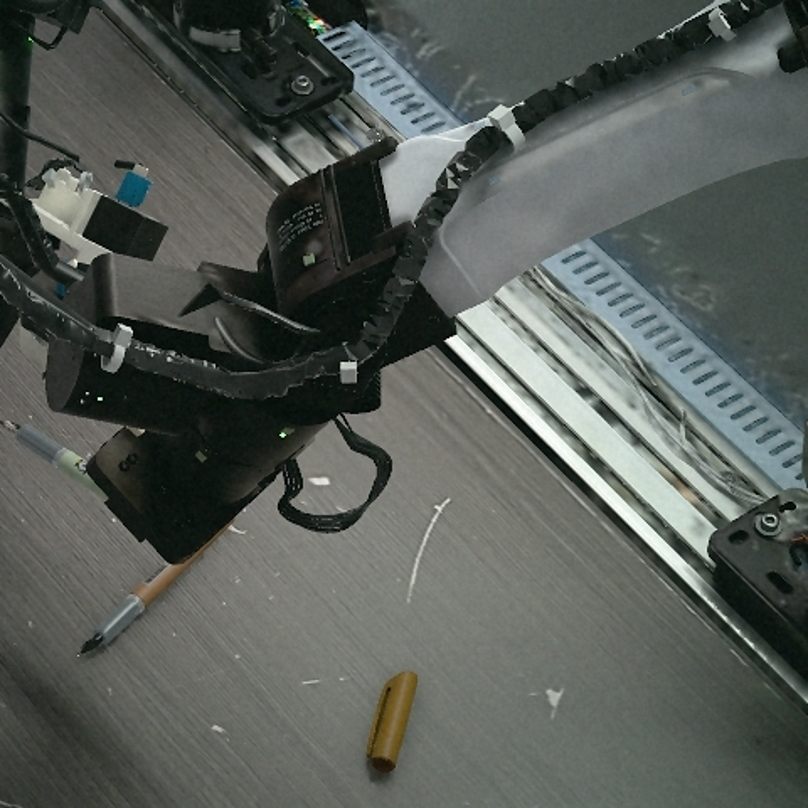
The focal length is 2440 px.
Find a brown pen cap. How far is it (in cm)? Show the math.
Location: (389, 704)
Edges: (378, 770), (402, 671)
Size in pixels = √((402 − 378)² + (770 − 671)²) = 102 px
Real size ≈ 5.6 cm
Depth = focal length × real size / size in pixels = 2440 × 5.6 / 102 = 134.0 cm
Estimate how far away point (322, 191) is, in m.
1.033
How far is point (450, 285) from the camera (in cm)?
101.4
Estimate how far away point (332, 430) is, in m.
1.416
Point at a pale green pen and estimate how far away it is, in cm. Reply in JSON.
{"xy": [73, 463], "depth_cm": 126.0}
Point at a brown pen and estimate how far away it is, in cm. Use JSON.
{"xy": [142, 598], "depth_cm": 131.7}
